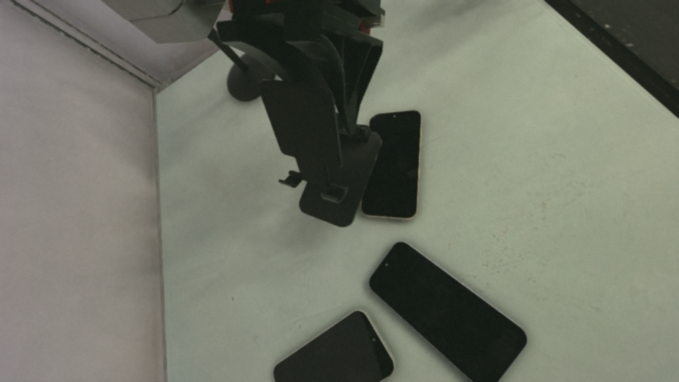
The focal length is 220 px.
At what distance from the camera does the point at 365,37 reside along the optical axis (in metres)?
0.150

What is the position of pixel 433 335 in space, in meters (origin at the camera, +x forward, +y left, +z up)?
(0.229, -0.098, -0.151)

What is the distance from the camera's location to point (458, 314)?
0.226m

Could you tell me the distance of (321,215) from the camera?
24.6 cm

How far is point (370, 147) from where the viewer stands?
0.247 m

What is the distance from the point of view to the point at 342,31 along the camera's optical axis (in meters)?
0.125

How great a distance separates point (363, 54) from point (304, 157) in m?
0.093

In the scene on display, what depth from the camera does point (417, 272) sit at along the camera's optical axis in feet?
0.810

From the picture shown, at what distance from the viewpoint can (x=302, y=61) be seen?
0.176m

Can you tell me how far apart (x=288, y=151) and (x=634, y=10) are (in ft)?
1.347

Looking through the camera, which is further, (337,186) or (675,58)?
(675,58)

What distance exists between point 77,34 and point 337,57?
25.53 inches

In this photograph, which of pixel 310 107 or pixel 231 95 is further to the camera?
pixel 231 95

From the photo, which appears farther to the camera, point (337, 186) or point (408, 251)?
point (408, 251)

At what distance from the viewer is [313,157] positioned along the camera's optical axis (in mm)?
186

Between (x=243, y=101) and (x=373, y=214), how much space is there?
0.342 meters

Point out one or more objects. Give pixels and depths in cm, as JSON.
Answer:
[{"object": "black folding phone stand", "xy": [343, 159], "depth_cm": 25.5}]

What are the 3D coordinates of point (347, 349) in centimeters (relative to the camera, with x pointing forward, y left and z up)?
(25.2, -0.9, -18.1)
